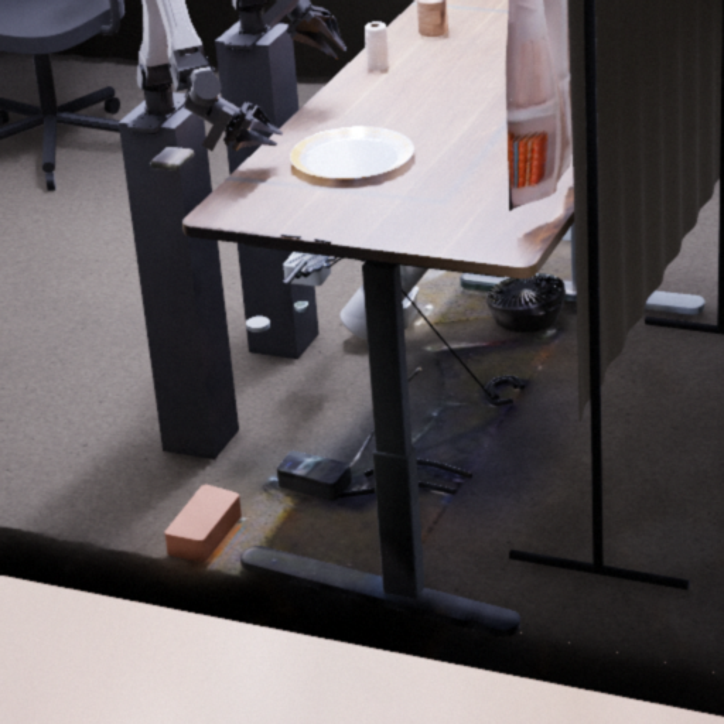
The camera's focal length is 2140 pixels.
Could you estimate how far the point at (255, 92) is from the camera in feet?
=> 17.0 feet
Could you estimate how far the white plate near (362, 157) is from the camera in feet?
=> 14.7 feet
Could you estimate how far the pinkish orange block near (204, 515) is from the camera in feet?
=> 15.8 feet
